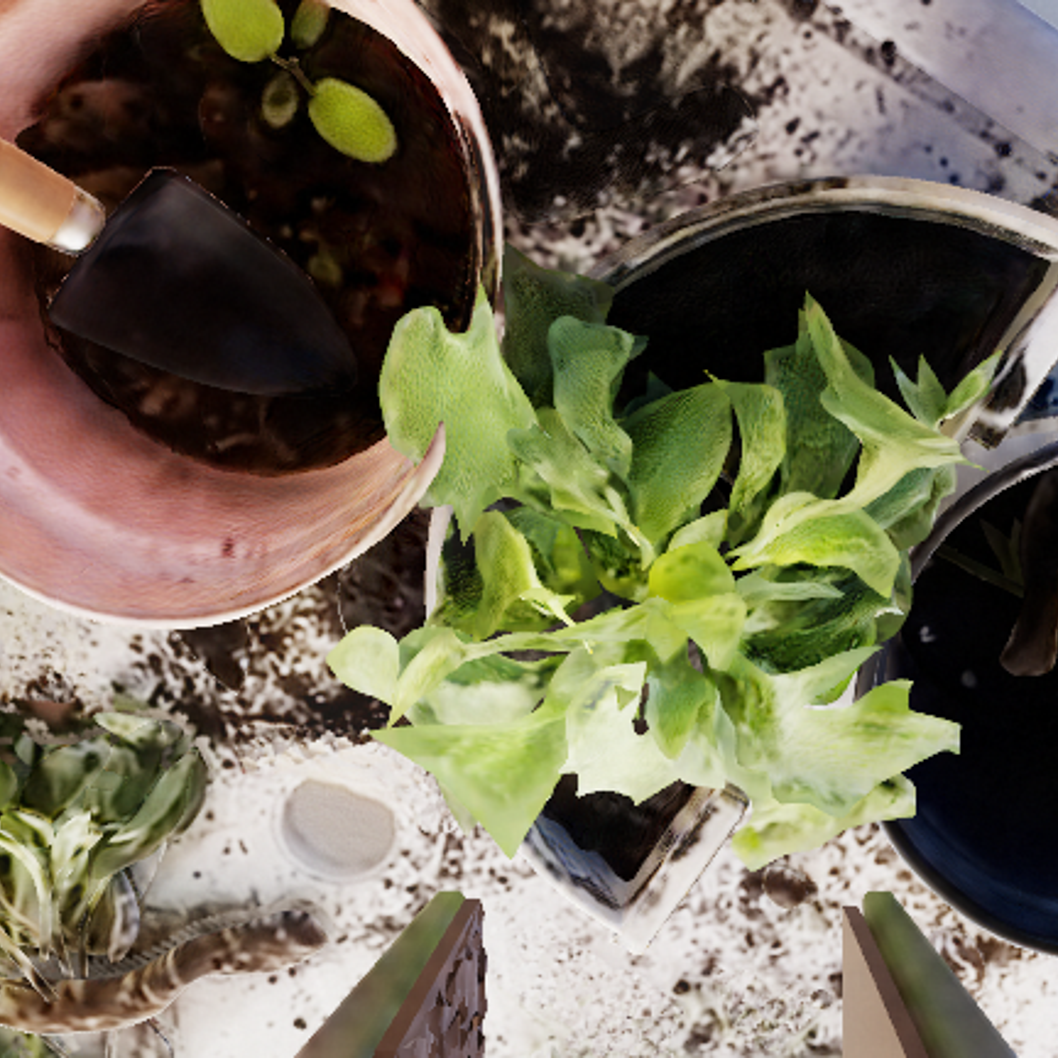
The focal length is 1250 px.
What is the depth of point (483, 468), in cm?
25.9
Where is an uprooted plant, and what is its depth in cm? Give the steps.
Position in the image: (25, 806)
Endpoints: (36, 744), (36, 1035)
Span in the image = 1035 - 744 = 291 px
Actual span ≈ 10.1 cm
Distance = focal length × actual span / span in the image = 1250 × 10.1 / 291 = 43.4 cm
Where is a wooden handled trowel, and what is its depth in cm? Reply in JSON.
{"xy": [172, 307], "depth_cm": 30.3}
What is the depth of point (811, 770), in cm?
26.1
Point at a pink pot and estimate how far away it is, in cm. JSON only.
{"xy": [35, 498], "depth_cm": 29.2}
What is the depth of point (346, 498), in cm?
31.1
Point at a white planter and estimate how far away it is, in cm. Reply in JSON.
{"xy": [1015, 304], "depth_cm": 29.7}
